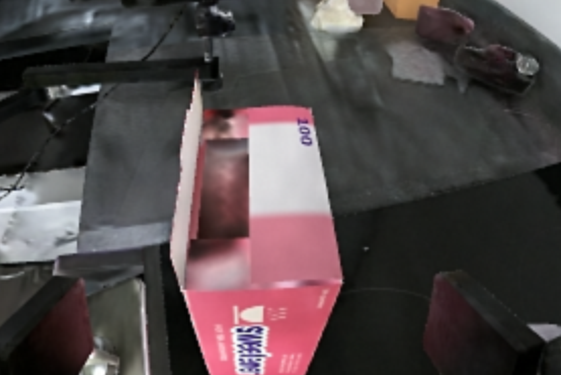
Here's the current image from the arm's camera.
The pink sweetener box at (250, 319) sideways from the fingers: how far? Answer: 0.1 inches to the left, more or less.
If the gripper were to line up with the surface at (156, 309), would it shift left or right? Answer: Going by the photo, left.
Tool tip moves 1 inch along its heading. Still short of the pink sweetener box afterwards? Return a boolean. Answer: true
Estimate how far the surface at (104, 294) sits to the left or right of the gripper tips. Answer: 5.1 inches to the left, more or less.
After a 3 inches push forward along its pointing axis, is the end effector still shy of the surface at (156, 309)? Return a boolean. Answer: true
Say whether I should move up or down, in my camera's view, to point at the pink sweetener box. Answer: Shift down.
